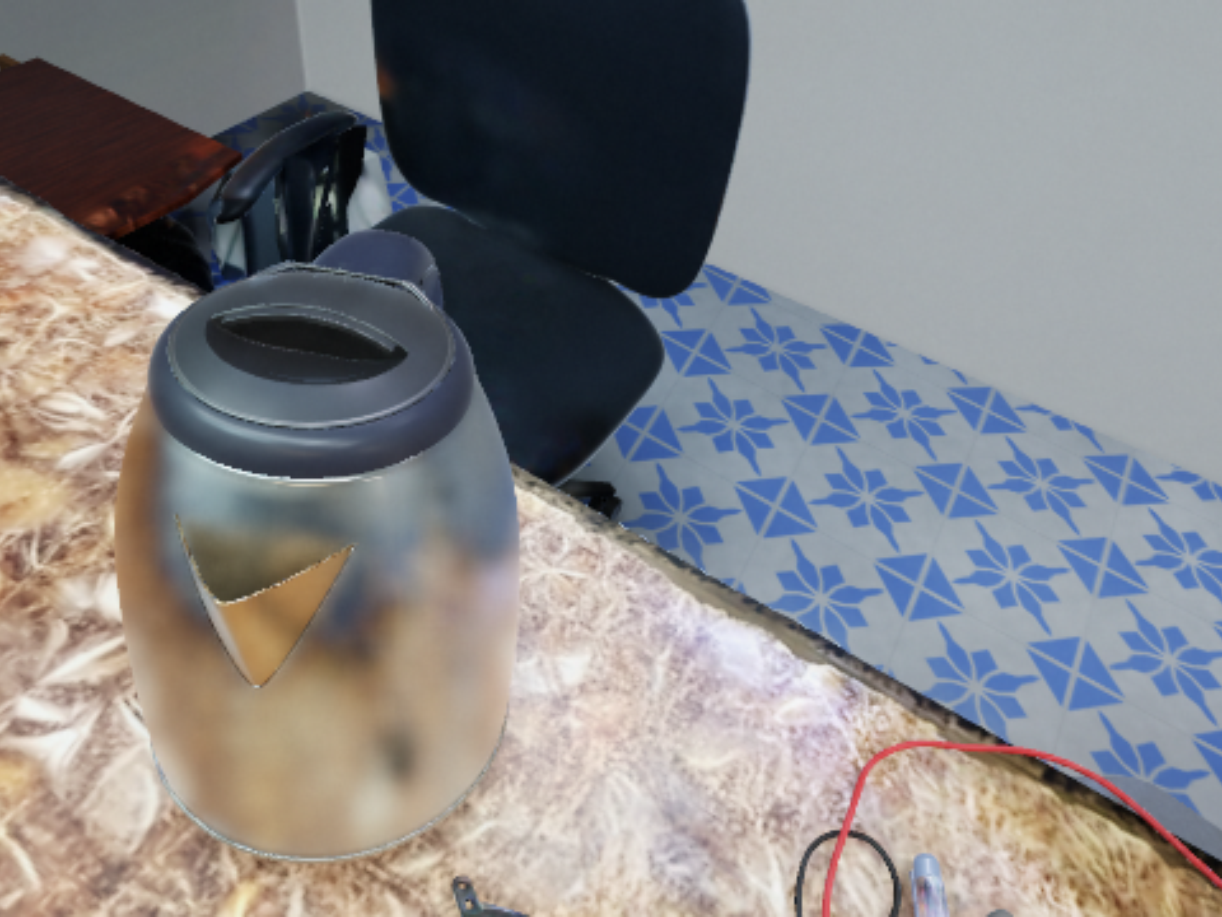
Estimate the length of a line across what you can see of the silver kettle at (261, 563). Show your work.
True size ≈ 13.2 cm
Edges: (117, 592), (519, 512)
Size in pixels = √((519 − 117)² + (592 − 512)²) = 410 px
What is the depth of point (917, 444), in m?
2.029
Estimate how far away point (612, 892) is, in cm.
37.8
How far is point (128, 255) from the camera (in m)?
0.629
